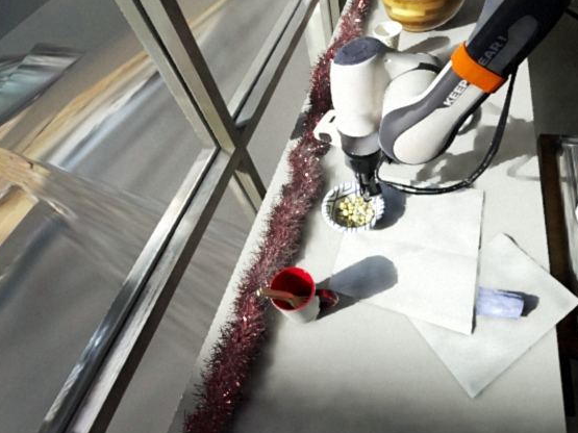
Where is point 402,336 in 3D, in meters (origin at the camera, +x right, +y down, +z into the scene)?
(0.220, 0.232, 0.626)

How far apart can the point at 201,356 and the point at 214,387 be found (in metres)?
0.090

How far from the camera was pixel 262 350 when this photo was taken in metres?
0.679

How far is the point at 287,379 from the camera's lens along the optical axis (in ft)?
2.088

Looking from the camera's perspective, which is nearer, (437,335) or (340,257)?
(437,335)

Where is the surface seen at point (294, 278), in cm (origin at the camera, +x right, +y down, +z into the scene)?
(1.3, 12.7, 67.4)

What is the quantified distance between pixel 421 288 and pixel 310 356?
10.25 inches

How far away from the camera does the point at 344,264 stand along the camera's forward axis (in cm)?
73.6

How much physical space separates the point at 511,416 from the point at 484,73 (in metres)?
0.533

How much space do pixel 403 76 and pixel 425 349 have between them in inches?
18.84

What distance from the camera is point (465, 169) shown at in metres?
0.799

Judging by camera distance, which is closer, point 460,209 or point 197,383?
point 197,383

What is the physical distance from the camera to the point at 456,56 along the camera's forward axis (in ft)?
1.179

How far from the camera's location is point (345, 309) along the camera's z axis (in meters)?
0.682

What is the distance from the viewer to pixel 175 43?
28.06 inches

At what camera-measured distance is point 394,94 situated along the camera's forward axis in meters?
0.461

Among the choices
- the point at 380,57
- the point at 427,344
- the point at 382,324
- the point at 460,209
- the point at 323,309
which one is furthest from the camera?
the point at 460,209

